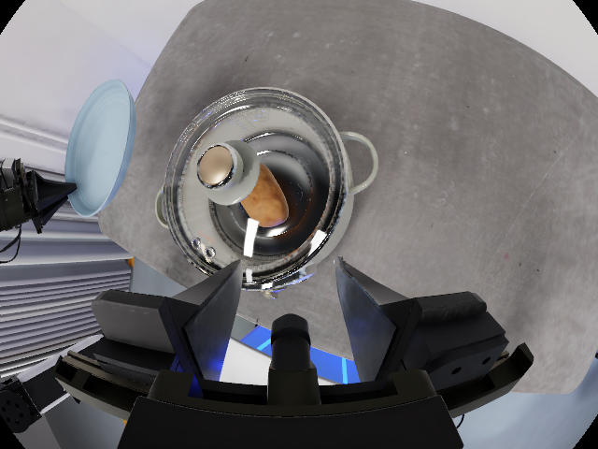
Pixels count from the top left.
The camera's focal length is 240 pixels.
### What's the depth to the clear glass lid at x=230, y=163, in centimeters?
21.0 cm.

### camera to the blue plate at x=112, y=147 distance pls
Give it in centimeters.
25.3 cm.

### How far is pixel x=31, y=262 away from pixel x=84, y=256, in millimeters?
358 mm.

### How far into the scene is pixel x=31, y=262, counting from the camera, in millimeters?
657 mm.

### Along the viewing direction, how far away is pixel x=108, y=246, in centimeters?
123.6 cm.

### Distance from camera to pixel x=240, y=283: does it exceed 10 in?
No.

